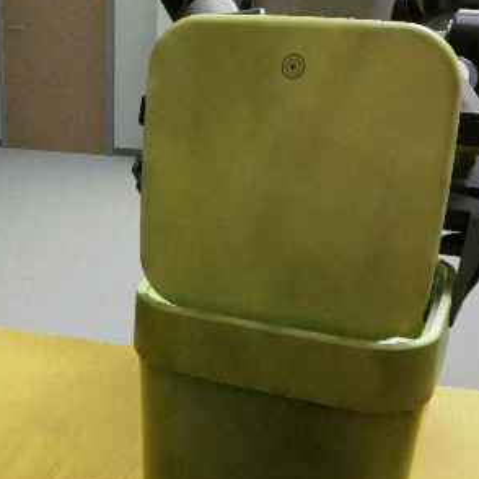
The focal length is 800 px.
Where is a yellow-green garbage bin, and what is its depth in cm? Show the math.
Pixel: (320, 393)
Edges: (133, 342), (444, 357)
Span in pixels = √((444 - 133)² + (357 - 342)²) = 311 px
True span ≈ 20.7 cm
Distance from the camera = focal length × true span / span in pixels = 800 × 20.7 / 311 = 53.2 cm
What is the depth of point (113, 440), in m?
1.004
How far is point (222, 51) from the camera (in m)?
0.489
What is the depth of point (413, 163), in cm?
46.2
